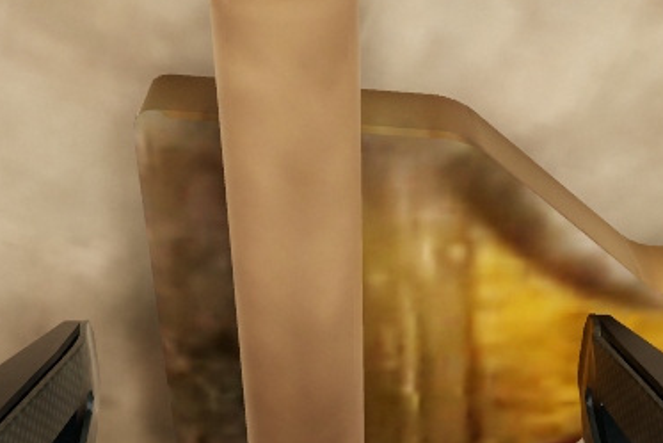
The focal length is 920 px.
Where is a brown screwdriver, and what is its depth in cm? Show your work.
Location: (315, 385)
Opposite edges: (229, 226), (362, 221)
Size in pixels = √((362 - 229)² + (226 - 221)²) = 133 px
Physical size ≈ 1.8 cm
Distance = focal length × physical size / size in pixels = 920 × 1.8 / 133 = 12.5 cm
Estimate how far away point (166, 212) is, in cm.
14.1
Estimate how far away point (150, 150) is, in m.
0.136
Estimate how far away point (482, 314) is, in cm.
15.1
